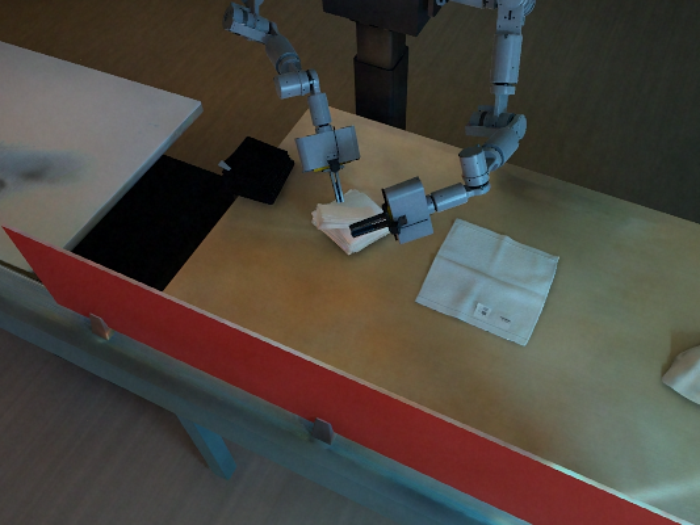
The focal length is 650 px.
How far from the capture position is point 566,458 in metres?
1.418

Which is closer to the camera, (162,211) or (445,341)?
(445,341)

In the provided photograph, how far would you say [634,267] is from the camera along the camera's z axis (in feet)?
5.602

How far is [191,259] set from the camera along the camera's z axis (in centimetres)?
177.9

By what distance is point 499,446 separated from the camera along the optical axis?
106.6cm

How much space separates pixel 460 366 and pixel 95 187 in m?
1.172

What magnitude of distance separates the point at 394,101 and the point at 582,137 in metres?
1.319

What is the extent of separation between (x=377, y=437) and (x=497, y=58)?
1.016m

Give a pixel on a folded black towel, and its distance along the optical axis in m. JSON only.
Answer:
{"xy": [254, 159], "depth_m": 1.848}

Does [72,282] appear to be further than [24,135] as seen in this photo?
No

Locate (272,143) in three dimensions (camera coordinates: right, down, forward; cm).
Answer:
(-36.5, -56.2, 309.0)

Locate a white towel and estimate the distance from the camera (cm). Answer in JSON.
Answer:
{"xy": [518, 278], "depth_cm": 169.5}

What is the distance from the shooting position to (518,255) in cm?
174.0

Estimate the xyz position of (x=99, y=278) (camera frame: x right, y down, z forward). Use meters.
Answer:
(-0.509, 0.033, 1.340)

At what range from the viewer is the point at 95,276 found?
4.392 ft

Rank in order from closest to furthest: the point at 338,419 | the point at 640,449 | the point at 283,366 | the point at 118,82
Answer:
the point at 283,366
the point at 338,419
the point at 640,449
the point at 118,82

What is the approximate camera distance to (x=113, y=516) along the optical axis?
83.20 inches

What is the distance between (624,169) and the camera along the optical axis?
114.57 inches

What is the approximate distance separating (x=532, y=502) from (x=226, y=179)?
1.171 m
